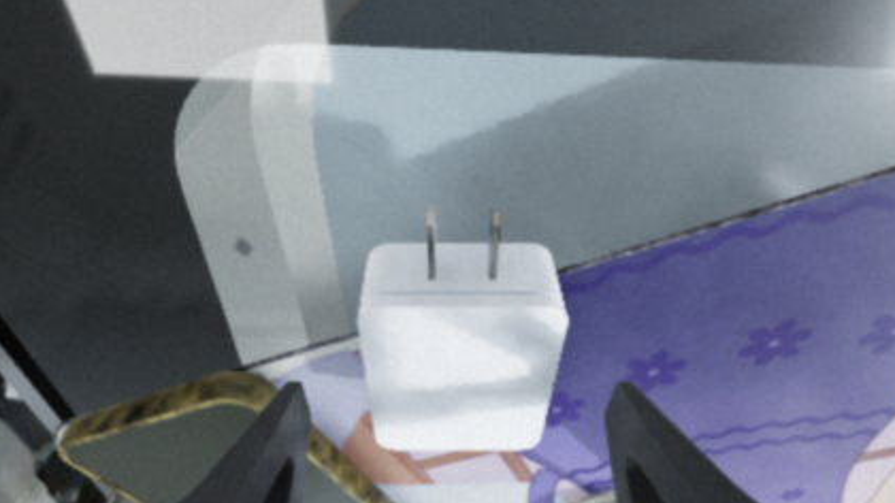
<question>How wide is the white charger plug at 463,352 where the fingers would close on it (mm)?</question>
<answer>about 44 millimetres</answer>
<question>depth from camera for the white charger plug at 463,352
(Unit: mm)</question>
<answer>about 111 millimetres</answer>
